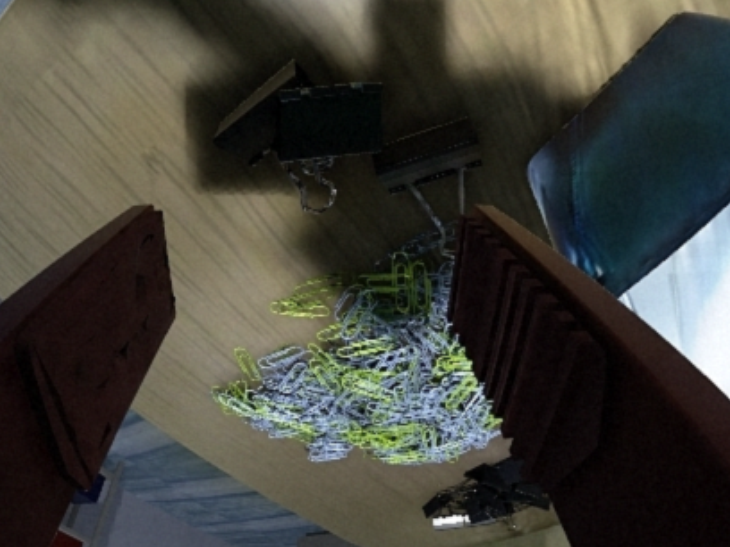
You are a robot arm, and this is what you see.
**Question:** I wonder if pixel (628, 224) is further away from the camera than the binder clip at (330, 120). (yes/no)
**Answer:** No.

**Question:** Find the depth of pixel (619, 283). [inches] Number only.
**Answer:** 4

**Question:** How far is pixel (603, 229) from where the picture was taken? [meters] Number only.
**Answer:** 0.12

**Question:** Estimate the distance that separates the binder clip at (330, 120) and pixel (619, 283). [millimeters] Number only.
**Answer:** 105

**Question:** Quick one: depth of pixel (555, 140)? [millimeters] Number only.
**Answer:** 165

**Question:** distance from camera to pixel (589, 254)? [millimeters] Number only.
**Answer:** 116

